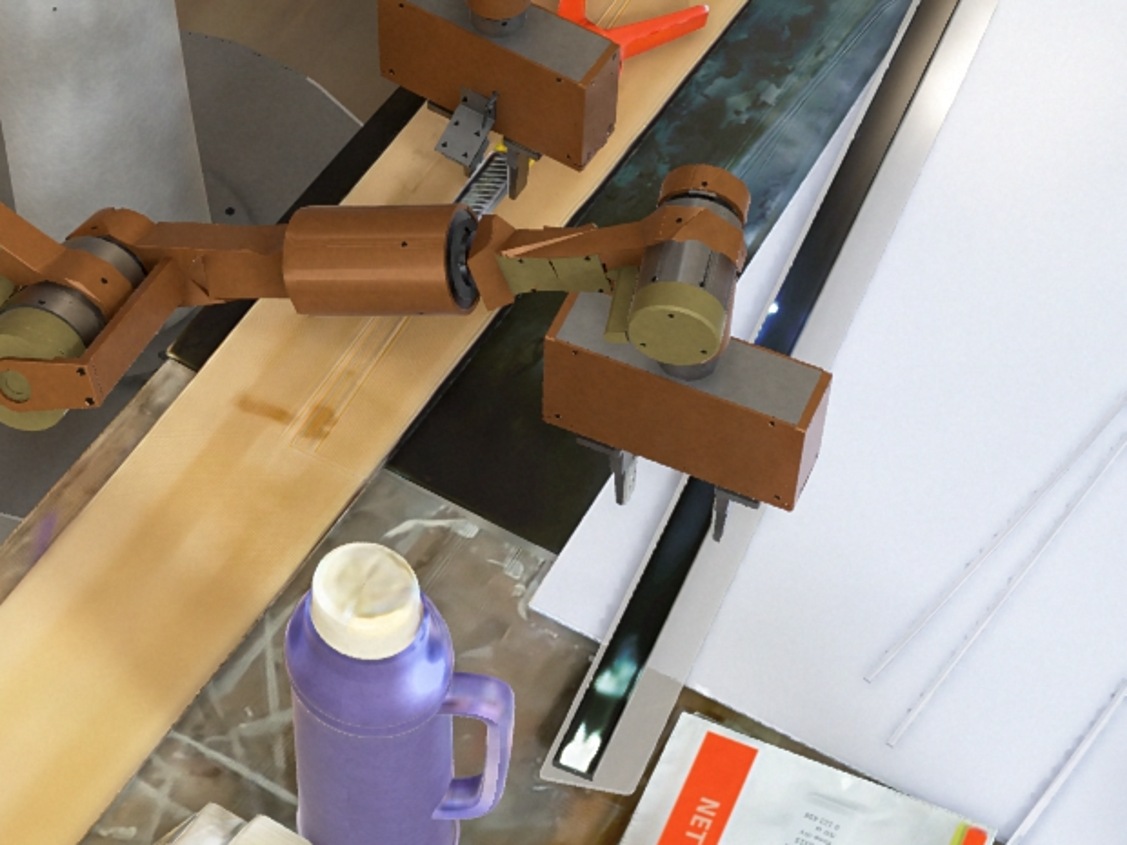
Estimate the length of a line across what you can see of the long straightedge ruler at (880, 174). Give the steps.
Real span ≈ 5.8 cm
Edges: (838, 155), (912, 189)
Span in the image = sqrt((912 - 838)^2 + (189 - 155)^2) = 81 px
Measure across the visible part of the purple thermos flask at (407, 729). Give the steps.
Real span ≈ 11.9 cm
Edges: (294, 729), (512, 729)
Span in the image = 512 - 294 = 218 px
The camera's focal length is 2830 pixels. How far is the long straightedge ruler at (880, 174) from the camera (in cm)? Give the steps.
Distance = focal length * real span / span in the image = 2830 * 5.8 / 81 = 202.6 cm
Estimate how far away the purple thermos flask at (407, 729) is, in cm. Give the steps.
Distance = focal length * real span / span in the image = 2830 * 11.9 / 218 = 154.5 cm
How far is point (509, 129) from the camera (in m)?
1.827
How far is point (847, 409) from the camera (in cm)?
185.7
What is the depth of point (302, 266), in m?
1.493
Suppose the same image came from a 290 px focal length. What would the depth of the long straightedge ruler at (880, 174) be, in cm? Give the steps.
Distance = focal length * real span / span in the image = 290 * 5.8 / 81 = 20.8 cm
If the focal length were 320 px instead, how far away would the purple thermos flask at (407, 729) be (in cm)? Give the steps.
Distance = focal length * real span / span in the image = 320 * 11.9 / 218 = 17.5 cm
